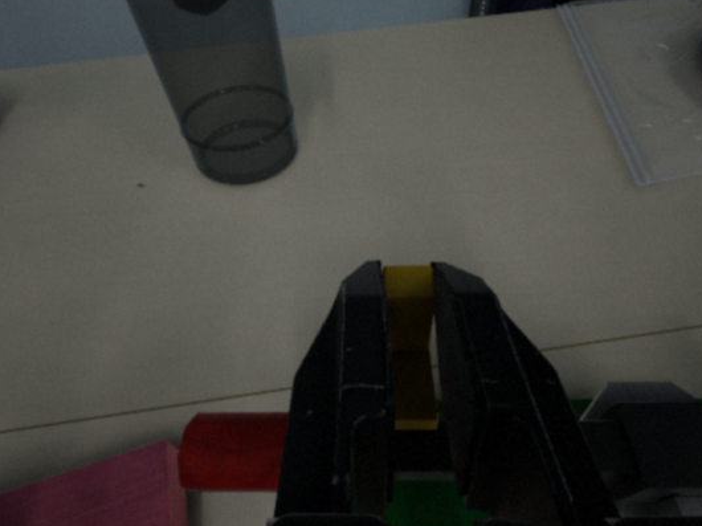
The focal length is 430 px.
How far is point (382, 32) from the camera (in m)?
0.457
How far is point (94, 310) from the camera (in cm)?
24.8
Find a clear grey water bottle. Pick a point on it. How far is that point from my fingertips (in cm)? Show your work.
Where the fingertips would meet: pixel (405, 270), depth ≈ 10.9 cm
Clear grey water bottle: pixel (228, 12), depth ≈ 22.5 cm
Ahead = object depth - fingertip depth = 22.5 - 10.9 = 11.6 cm
Right of the fingertips ≈ -8.1 cm
Down from the fingertips ≈ -13.4 cm
Distance = √(ahead² + right² + down²) = √(11.6² + (-8.1)² + (-13.4)²) = 19.5 cm
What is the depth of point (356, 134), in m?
0.345
